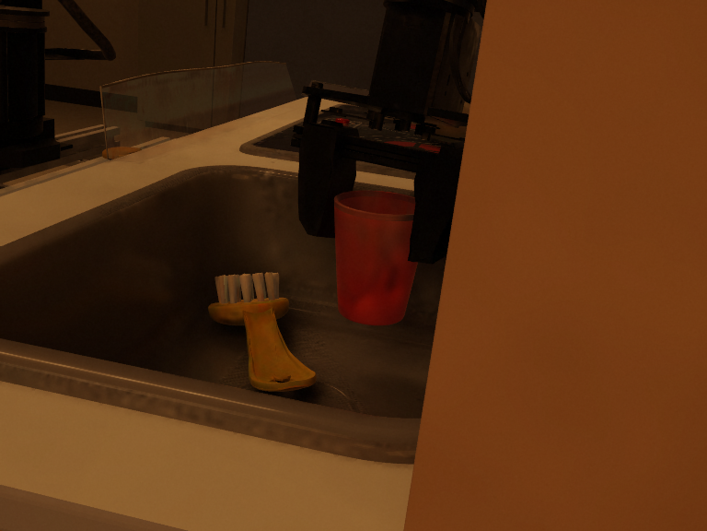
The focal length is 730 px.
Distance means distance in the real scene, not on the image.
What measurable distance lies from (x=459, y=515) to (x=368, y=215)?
184 millimetres

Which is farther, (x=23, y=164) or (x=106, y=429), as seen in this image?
(x=23, y=164)

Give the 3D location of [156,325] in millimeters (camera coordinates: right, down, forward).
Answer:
(-93, 29, 347)

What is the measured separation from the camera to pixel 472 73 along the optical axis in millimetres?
880

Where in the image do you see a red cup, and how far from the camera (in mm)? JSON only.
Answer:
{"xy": [376, 231], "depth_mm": 306}

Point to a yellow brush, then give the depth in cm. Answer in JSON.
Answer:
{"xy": [260, 339], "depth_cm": 34.7}

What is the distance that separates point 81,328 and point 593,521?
0.22 m

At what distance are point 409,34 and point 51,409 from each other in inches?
8.18

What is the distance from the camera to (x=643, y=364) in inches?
4.59

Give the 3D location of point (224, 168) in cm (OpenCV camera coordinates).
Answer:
(-6.9, -5.2, 39.2)

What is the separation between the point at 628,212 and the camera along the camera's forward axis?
11.0 centimetres

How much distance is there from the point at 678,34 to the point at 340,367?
0.869 ft

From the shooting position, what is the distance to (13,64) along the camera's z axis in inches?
19.15

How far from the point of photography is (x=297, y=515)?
5.57 inches

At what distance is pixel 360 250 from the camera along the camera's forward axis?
0.31 meters

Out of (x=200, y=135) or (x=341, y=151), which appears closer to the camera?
(x=341, y=151)

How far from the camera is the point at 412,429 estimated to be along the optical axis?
165 mm

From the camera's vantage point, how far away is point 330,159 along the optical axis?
318 mm

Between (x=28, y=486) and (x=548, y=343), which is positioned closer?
(x=548, y=343)
